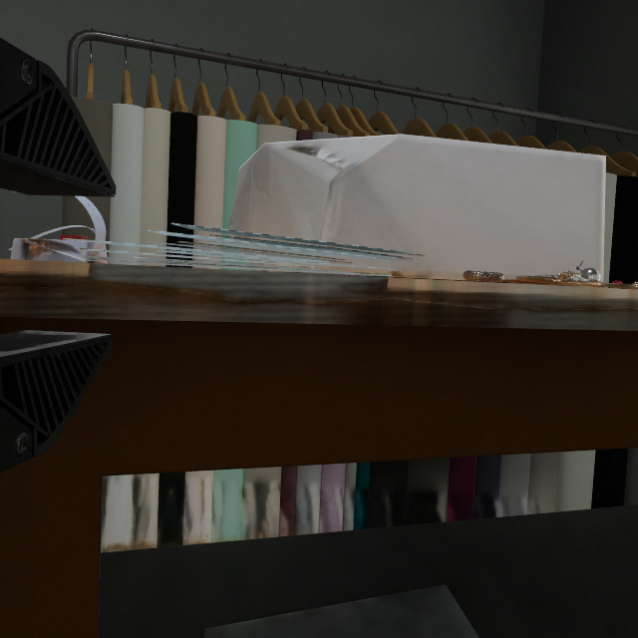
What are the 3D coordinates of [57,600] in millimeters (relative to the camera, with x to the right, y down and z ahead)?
(-134, 144, 333)

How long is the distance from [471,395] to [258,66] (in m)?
1.444

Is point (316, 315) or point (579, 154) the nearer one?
point (316, 315)

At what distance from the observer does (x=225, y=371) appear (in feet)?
1.156

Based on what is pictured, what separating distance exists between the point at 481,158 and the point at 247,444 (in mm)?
369

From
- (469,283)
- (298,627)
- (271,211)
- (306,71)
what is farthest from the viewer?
(306,71)

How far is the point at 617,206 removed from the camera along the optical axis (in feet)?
6.248

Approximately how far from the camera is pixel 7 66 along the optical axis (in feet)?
0.436

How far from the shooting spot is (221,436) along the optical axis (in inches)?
13.96

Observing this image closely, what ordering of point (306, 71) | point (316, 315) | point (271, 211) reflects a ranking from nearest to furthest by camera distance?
1. point (316, 315)
2. point (271, 211)
3. point (306, 71)

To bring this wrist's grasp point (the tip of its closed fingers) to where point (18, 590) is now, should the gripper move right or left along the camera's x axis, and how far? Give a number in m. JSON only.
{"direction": "left", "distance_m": 0.078}

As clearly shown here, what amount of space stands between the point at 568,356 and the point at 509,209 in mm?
217

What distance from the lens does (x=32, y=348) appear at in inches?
5.97

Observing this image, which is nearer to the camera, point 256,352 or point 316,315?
point 316,315

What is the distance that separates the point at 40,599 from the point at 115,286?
0.595 feet

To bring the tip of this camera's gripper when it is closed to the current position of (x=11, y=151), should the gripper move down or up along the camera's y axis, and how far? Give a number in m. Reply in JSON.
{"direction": "up", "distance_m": 0.020}

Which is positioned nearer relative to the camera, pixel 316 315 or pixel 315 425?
pixel 316 315

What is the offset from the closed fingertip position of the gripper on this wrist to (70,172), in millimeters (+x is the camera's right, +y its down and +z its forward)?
(10, -21, -29)

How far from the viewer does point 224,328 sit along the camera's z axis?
35.0 centimetres

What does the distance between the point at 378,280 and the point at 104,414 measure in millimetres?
157

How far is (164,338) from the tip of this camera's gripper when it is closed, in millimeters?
151

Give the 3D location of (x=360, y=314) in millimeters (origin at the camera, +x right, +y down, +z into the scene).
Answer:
(19, -2, 295)

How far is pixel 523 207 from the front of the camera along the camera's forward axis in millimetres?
607

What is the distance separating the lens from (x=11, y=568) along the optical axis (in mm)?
325

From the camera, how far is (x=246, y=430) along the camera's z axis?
0.359 meters

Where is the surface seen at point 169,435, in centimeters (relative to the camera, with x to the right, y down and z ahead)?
(-7.9, 6.2, 34.5)

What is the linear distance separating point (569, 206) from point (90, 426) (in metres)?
0.489
